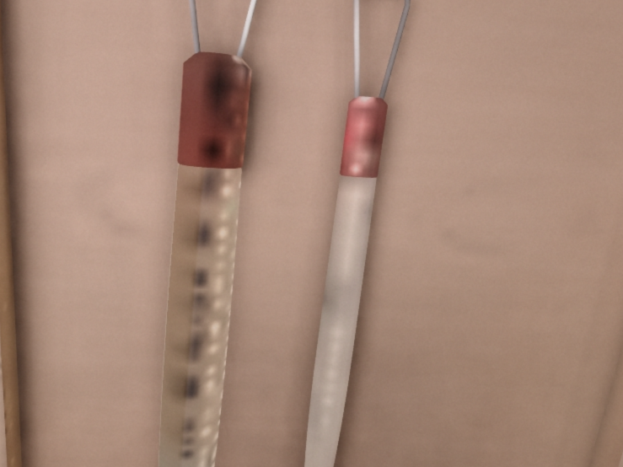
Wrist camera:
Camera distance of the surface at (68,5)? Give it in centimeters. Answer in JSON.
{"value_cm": 17.3}

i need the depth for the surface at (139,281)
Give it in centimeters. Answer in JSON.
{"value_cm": 19.7}

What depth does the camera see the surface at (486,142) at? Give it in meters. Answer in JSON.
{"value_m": 0.210}

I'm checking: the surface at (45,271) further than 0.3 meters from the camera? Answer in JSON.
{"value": false}

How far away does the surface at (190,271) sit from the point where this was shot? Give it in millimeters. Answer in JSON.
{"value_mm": 180}

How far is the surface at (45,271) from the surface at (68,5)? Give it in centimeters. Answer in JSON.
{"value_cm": 9.8}

